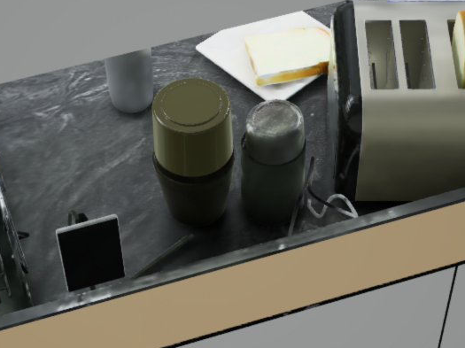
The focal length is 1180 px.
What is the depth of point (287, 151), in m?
1.55
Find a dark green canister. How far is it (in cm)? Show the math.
Location: (273, 202)
Edge pixels: (241, 177), (304, 177)
Span in the image = 304 - 241 = 63 px
True span ≈ 8.7 cm
Distance = focal length × true span / span in the image = 1180 × 8.7 / 63 = 163.0 cm
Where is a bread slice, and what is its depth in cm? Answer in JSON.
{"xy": [305, 49], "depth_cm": 183.9}
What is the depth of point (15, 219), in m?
1.68
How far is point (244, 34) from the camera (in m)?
1.90
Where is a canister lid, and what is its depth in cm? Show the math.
Location: (278, 143)
Edge pixels: (275, 99), (275, 164)
Span in the image = 164 - 99 = 65 px
True span ≈ 8.9 cm
Distance = focal length × true span / span in the image = 1180 × 8.9 / 65 = 161.6 cm
